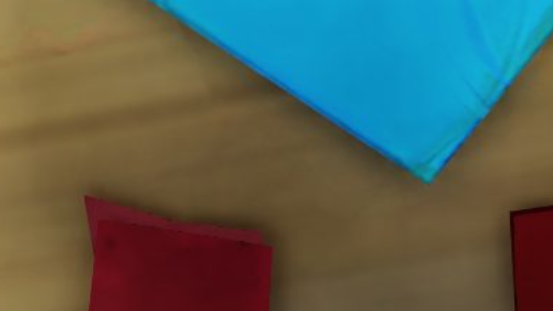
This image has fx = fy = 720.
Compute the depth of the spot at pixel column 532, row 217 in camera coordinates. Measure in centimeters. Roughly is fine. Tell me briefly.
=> Looks like 16 cm.
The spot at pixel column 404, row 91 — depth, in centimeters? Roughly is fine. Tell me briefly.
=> I'd estimate 15 cm.
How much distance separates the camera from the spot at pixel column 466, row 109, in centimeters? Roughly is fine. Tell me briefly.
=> About 15 cm from the camera.
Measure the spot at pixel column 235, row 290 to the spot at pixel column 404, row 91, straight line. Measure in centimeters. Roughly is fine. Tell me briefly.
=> 6 cm
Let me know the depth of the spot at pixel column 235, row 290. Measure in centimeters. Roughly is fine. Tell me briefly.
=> I'd say 16 cm.
